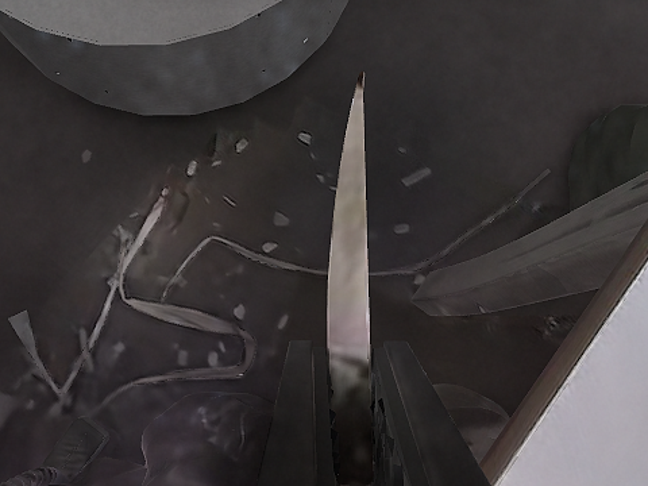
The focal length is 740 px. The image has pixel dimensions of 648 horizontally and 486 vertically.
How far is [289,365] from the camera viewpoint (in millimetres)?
116

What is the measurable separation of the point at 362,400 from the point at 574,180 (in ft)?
3.03

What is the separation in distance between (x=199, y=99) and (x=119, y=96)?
94 millimetres

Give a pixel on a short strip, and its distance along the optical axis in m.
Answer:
(26, 332), 0.942 m

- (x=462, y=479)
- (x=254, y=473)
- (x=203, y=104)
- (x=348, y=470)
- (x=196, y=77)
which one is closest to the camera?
(x=462, y=479)

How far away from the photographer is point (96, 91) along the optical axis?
87.9cm

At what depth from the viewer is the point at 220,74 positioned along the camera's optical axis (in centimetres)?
83.6

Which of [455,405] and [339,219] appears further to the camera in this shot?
[455,405]

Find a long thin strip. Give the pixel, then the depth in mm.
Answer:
[466,234], 987 mm

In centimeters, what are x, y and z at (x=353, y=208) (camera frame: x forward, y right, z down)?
(13.2, 0.5, -0.6)

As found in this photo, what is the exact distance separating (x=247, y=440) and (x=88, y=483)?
7.07 inches

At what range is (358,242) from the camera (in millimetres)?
130

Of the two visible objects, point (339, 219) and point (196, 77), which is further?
point (196, 77)

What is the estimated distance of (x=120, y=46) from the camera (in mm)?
724

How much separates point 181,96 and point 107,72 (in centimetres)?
9.9

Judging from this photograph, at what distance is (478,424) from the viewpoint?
76.2 centimetres

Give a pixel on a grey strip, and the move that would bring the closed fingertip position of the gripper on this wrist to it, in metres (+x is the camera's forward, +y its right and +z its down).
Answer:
[155,311], offset (0.824, -0.221, 0.059)

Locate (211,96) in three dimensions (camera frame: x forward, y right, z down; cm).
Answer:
(89.4, -13.6, -17.7)

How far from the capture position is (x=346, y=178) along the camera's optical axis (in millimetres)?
133

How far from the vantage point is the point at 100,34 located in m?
0.72
